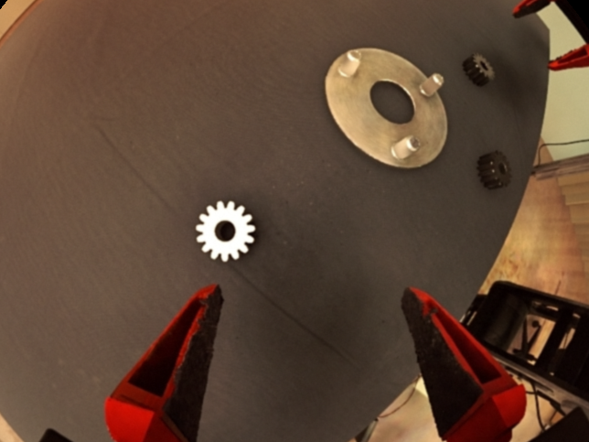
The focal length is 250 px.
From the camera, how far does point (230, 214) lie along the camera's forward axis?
17.2cm

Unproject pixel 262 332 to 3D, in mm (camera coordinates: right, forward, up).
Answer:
(-26, 194, -93)

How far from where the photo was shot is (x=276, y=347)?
0.195m

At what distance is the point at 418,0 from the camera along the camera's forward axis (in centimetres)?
24.9

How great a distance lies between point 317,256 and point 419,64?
0.253 m

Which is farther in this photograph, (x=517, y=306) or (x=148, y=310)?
(x=517, y=306)

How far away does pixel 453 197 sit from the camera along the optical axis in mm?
226

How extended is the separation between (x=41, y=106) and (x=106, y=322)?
0.896 ft

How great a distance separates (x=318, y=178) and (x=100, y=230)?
20.2 cm

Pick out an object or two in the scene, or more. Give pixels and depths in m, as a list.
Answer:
- silver gear (210, 239): 0.169 m
- silver carrier (431, 125): 0.219 m

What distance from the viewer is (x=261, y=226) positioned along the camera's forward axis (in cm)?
19.9

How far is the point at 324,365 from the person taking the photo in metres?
0.199

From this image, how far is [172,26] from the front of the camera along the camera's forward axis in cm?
19.9

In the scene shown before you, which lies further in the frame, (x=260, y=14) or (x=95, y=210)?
(x=260, y=14)

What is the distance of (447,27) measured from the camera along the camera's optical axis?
0.825ft

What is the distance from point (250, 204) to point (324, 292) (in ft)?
0.310

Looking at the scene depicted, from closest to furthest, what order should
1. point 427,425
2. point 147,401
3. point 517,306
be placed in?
point 147,401 < point 517,306 < point 427,425

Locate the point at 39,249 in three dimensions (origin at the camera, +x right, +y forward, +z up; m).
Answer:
(-0.268, 0.167, -0.025)
